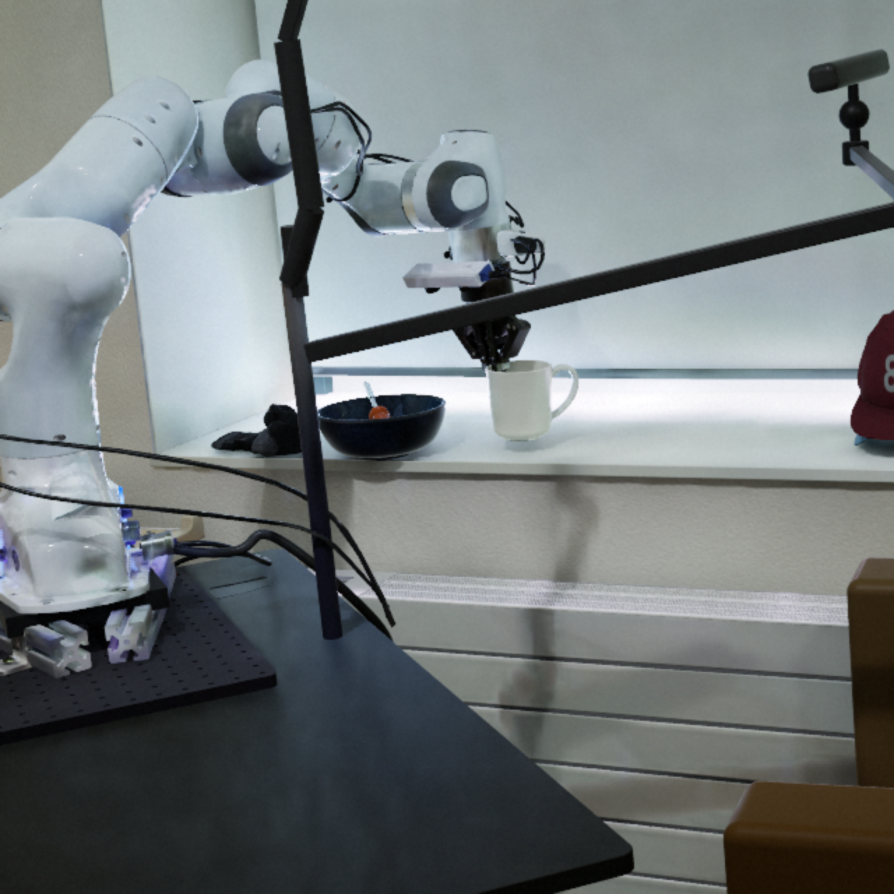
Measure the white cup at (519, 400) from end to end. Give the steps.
Real size ≈ 12.3 cm
Edge pixels: (488, 400), (574, 400)
Apparent size = 574 − 488 = 86 px
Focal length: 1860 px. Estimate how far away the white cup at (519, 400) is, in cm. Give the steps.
Distance from the camera = focal length × real size / apparent size = 1860 × 12.3 / 86 = 266.0 cm
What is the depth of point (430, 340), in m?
2.983
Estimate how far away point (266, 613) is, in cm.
205.1
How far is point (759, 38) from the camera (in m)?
2.644
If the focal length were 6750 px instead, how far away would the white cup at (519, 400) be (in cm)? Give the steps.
Distance from the camera = focal length × real size / apparent size = 6750 × 12.3 / 86 = 965.4 cm
